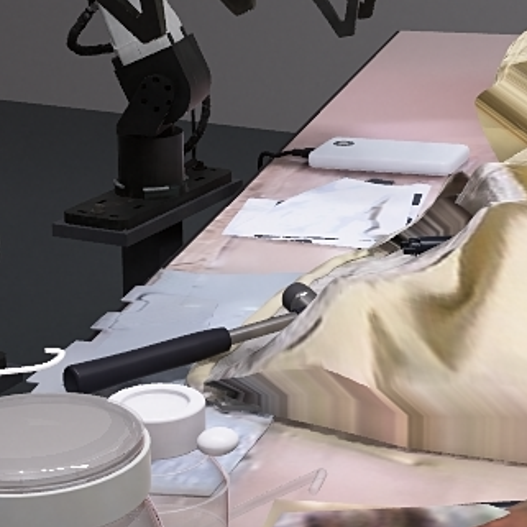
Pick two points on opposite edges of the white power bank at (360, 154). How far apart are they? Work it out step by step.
Physical span ≈ 21.9 cm
Edge pixels: (261, 152), (467, 158)
Span in the image = √((467 − 261)² + (158 − 152)²) = 206 px
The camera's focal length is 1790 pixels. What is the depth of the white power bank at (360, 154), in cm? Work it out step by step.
Distance = focal length × physical span / span in the image = 1790 × 21.9 / 206 = 190.3 cm
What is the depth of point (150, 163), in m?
1.681
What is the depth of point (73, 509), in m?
0.715
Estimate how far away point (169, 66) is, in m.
1.656
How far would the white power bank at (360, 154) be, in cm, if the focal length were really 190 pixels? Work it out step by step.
Distance = focal length × physical span / span in the image = 190 × 21.9 / 206 = 20.2 cm
